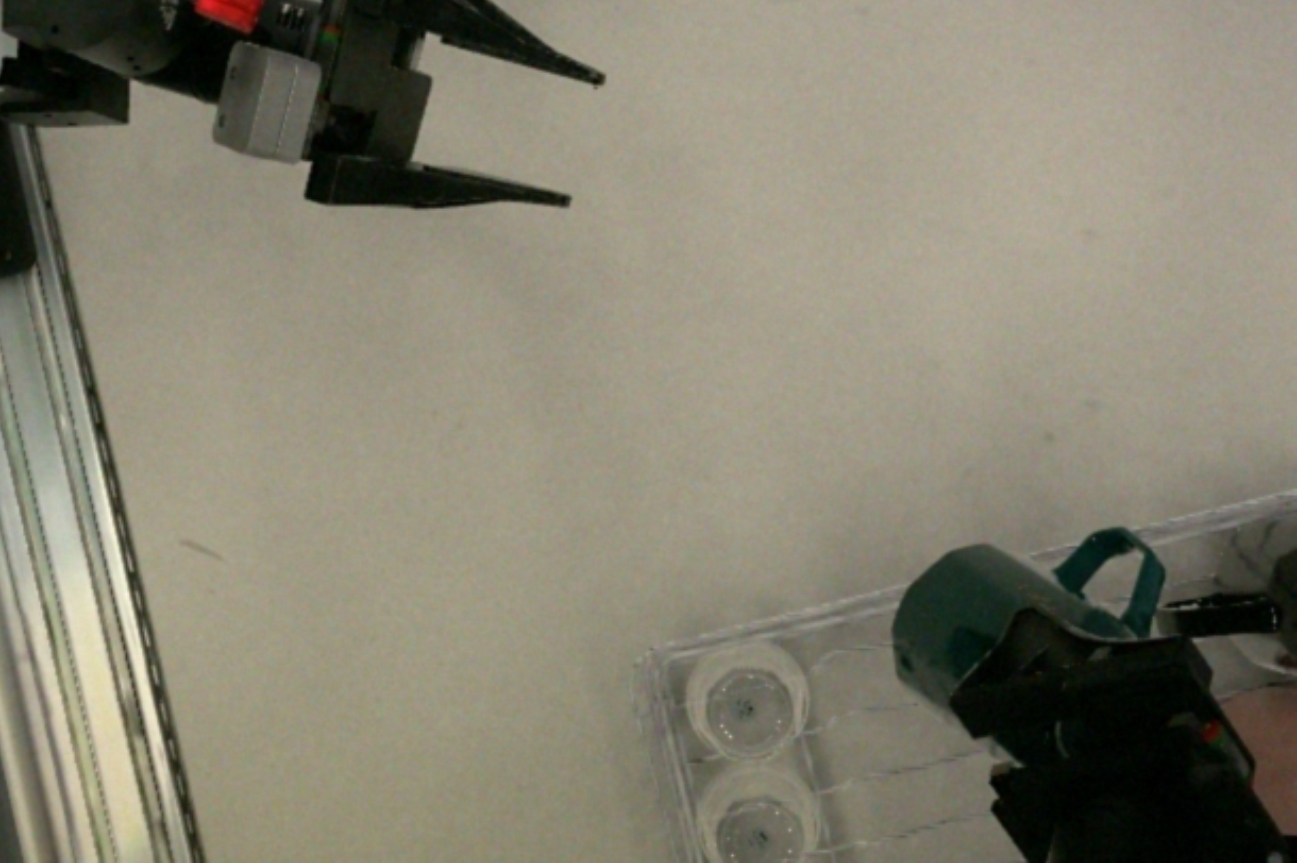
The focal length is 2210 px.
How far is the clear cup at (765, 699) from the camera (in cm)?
111.4
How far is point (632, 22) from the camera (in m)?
1.206
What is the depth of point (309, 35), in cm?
91.8
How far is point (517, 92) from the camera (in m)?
1.207
